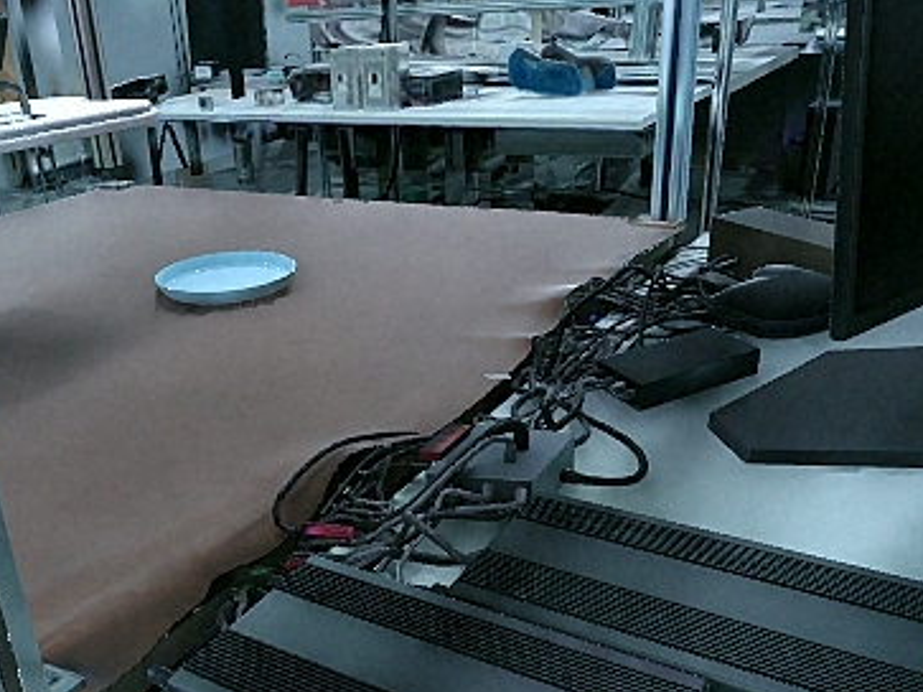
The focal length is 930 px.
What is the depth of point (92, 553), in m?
0.654
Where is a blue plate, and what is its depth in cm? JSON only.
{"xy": [268, 268], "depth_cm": 127.8}
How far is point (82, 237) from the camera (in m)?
1.556
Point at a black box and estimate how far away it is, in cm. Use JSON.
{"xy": [700, 354], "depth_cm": 87.0}
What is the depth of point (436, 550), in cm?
65.4
